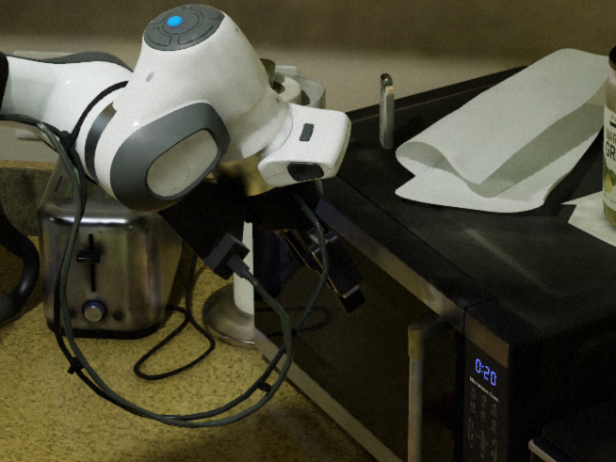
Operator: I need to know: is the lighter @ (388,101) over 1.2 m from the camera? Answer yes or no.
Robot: yes
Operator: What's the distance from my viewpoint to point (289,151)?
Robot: 2.10 m
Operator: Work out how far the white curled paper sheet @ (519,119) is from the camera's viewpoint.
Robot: 2.52 m
